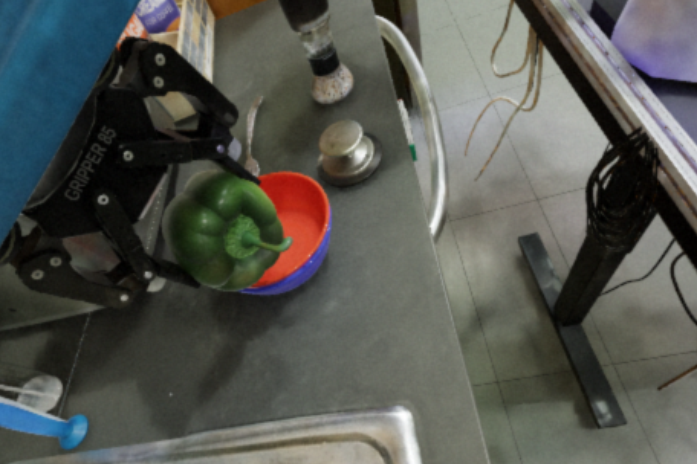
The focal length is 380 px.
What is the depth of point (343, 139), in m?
0.42
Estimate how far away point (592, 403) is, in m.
0.93
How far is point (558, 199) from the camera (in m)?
1.31
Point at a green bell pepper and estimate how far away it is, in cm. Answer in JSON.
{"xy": [208, 246], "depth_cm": 23.9}
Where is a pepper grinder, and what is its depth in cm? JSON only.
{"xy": [321, 61], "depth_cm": 48.2}
